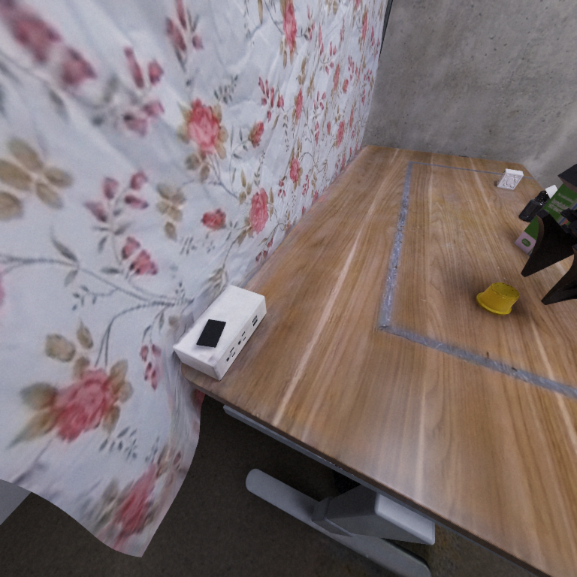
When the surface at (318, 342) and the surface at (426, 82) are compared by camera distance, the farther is the surface at (426, 82).
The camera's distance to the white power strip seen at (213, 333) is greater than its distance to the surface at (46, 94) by 16cm.
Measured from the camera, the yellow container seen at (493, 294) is 42cm away.
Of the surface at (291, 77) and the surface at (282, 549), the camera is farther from the surface at (282, 549).
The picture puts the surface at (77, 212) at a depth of 21cm.
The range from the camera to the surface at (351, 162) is 106cm.
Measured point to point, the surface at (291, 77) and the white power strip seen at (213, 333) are 50cm apart.
